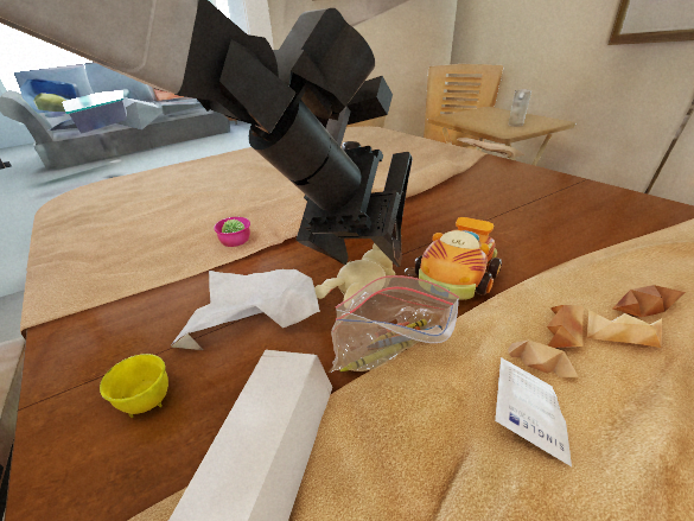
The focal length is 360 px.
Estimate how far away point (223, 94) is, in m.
0.245
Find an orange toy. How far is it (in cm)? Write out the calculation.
Position in the image: (475, 253)
Endpoints: (433, 238), (498, 274)
Size in the image = √((498 − 433)² + (274 − 238)²) = 74 px
Real size ≈ 9.8 cm
Distance from the camera = focal length × real size ÷ size in the image = 360 × 9.8 ÷ 74 = 47.7 cm
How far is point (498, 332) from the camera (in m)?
0.384
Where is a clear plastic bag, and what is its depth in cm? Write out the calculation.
Position in the image: (387, 296)
Endpoints: (332, 341), (452, 293)
Size in the image = √((452 − 332)² + (341 − 293)²) = 129 px
Real size ≈ 13.4 cm
Distance from the camera = focal length × real size ÷ size in the image = 360 × 13.4 ÷ 129 = 37.4 cm
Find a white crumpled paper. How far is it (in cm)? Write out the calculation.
Position in the image: (280, 291)
Endpoints: (193, 313), (312, 281)
Size in the image = √((312 − 193)² + (313 − 281)²) = 123 px
Real size ≈ 16.0 cm
Distance from the camera = focal length × real size ÷ size in the image = 360 × 16.0 ÷ 123 = 46.8 cm
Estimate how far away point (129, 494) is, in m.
0.295
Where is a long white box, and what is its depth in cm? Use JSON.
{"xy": [282, 391], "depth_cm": 31.5}
